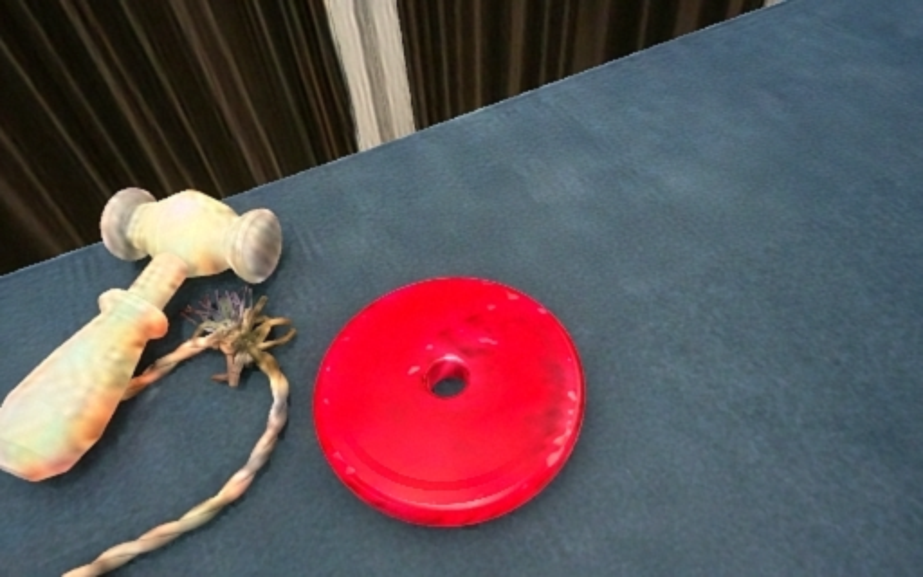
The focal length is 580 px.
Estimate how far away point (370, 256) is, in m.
0.264
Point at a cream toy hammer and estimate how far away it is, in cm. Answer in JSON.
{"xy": [73, 386], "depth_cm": 19.8}
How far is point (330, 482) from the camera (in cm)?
19.8
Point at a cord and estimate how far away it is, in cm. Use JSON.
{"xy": [231, 330], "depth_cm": 23.2}
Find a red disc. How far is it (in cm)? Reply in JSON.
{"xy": [527, 377], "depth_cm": 20.3}
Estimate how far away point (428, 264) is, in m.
0.259
